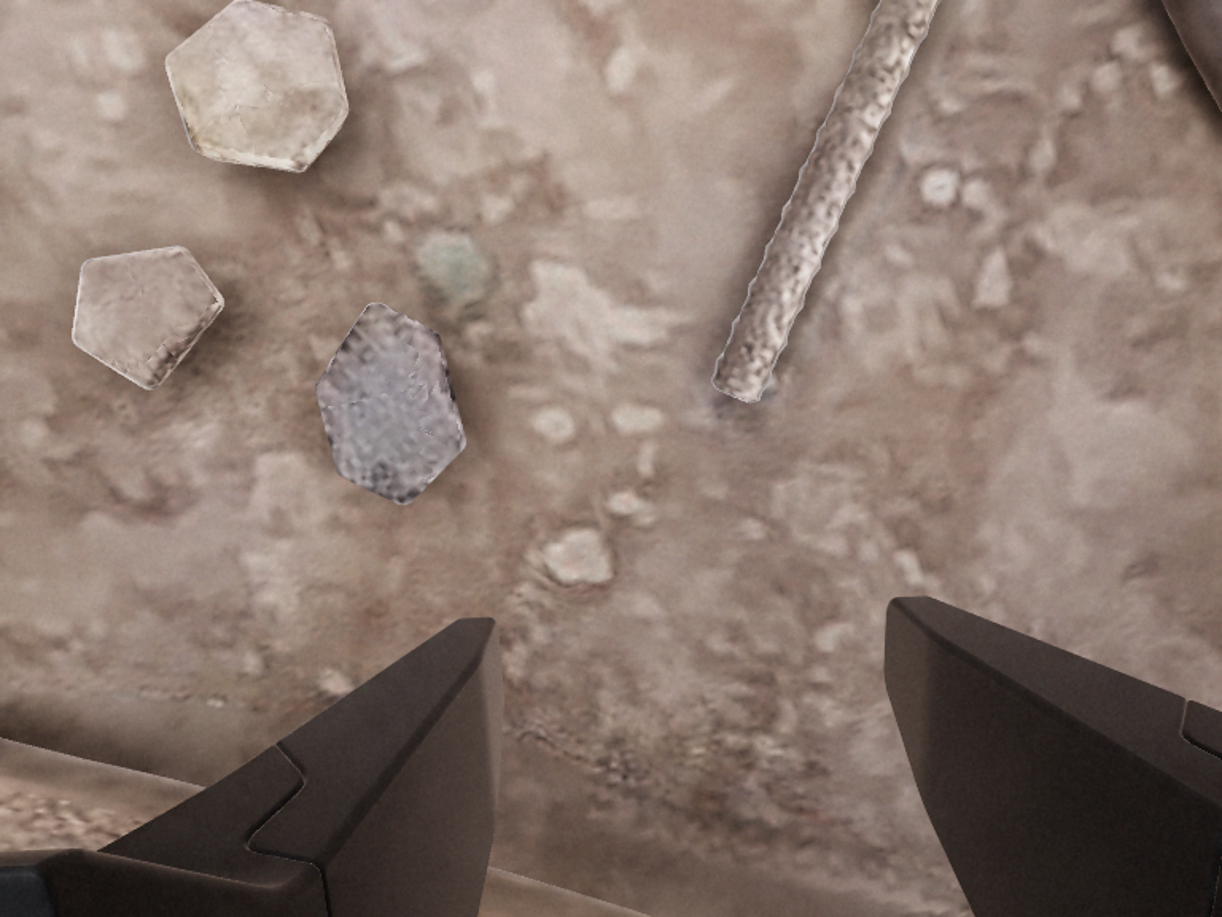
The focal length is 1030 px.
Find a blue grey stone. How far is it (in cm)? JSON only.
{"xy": [371, 390], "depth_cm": 17.1}
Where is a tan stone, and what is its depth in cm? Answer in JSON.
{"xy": [236, 99], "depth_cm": 16.2}
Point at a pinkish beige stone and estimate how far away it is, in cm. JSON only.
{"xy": [137, 306], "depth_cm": 16.5}
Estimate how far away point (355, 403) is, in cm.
17.1
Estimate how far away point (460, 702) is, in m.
0.086
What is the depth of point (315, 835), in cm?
6.0
